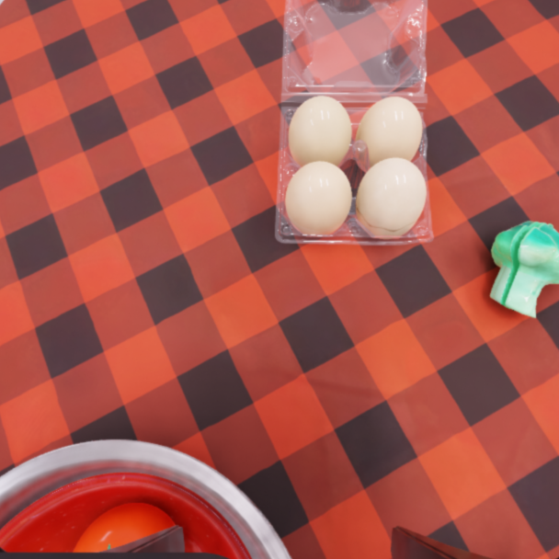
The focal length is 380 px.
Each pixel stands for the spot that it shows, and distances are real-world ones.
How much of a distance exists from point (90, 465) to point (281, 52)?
33.5 centimetres

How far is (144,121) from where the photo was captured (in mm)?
319

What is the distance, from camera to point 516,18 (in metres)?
0.323

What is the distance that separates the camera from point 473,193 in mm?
288

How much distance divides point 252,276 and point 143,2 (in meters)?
0.285

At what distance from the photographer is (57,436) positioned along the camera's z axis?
265 millimetres

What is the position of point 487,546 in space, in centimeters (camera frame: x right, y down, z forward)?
(12.8, 16.4, 23.5)

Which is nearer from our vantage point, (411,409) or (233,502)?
(233,502)

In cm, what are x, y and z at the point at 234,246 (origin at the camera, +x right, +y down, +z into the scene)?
(-3.4, -2.5, 28.9)

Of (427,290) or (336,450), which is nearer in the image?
(336,450)

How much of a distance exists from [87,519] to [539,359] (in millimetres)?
309

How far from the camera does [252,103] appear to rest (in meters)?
0.317

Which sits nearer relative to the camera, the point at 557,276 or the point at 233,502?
the point at 233,502

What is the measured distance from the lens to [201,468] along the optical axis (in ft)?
0.606

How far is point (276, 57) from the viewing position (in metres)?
0.327

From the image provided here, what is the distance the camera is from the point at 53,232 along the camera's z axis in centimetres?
30.0

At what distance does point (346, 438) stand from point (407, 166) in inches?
7.00
